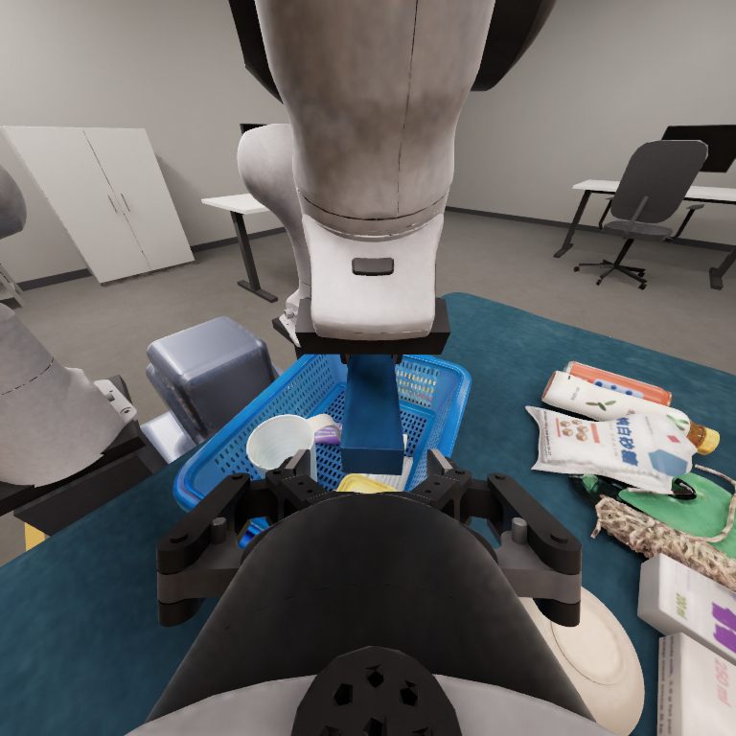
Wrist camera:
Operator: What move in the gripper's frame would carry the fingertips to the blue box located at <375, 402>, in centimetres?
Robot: Right: 0.6 centimetres, then up: 3.0 centimetres, then forward: 7.6 centimetres
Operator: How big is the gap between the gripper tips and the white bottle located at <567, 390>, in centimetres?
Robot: 44.4 centimetres
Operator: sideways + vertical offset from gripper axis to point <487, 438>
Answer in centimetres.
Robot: Right: 19.8 centimetres, then down: 6.1 centimetres
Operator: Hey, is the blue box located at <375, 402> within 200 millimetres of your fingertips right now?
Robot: Yes
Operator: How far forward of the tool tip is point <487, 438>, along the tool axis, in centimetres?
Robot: 27.2 centimetres
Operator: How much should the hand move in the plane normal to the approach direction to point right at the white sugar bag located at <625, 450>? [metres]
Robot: Right: 0.361 metres, then down: 0.058 metres
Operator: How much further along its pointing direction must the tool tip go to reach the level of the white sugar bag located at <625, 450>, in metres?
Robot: 0.199 metres
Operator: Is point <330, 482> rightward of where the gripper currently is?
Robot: No
